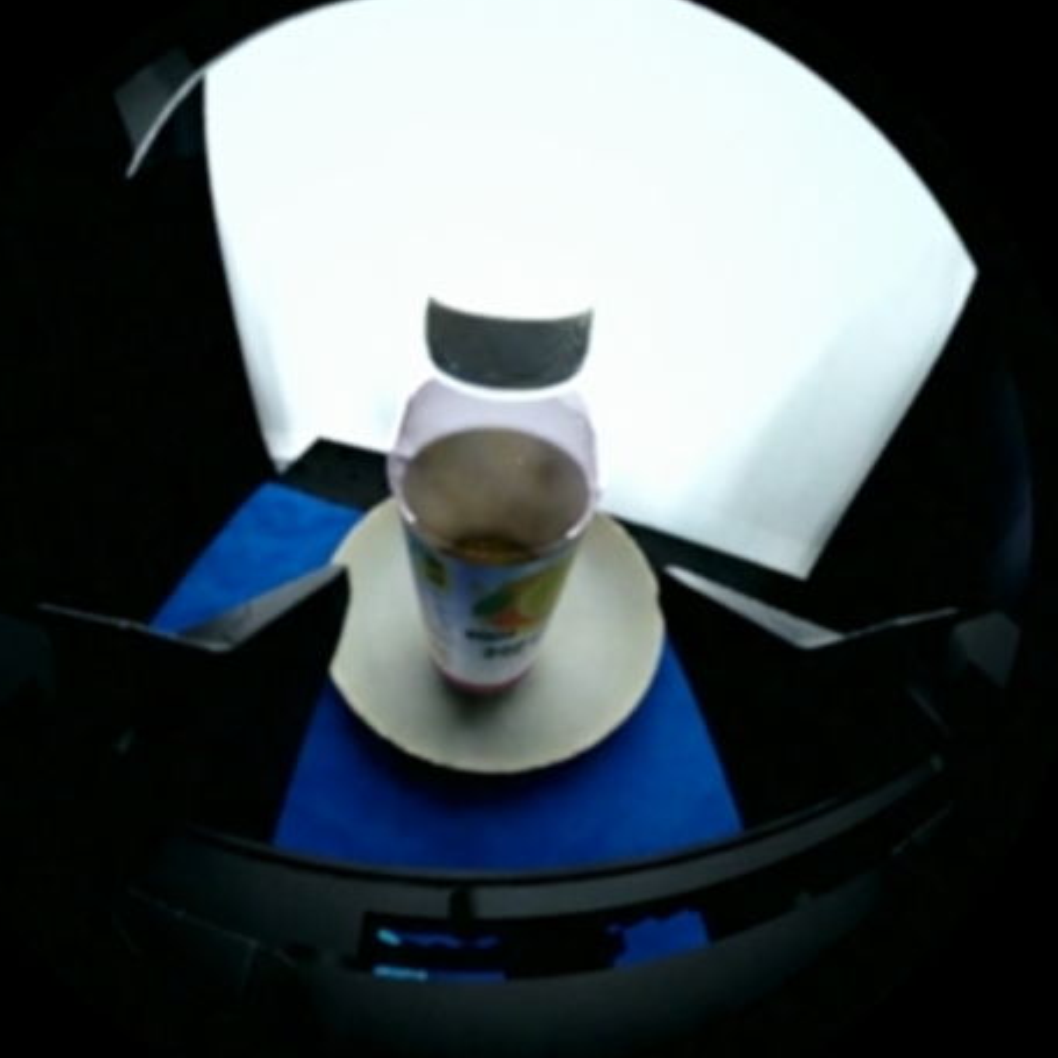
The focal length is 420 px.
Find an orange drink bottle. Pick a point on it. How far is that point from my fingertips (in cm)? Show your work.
Where the fingertips would meet: pixel (508, 586), depth ≈ 11.2 cm
Orange drink bottle: pixel (542, 470), depth ≈ 9.7 cm
Forward = object depth - fingertip depth = 9.7 - 11.2 = -1.5 cm
Right of the fingertips ≈ 0.7 cm
Down from the fingertips ≈ -2.9 cm
Straight-line distance = √(forward² + right² + down²) = √((-1.5)² + 0.7² + (-2.9)²) = 3.3 cm
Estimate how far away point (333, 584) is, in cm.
9.6
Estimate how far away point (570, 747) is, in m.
0.186
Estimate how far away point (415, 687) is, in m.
0.225
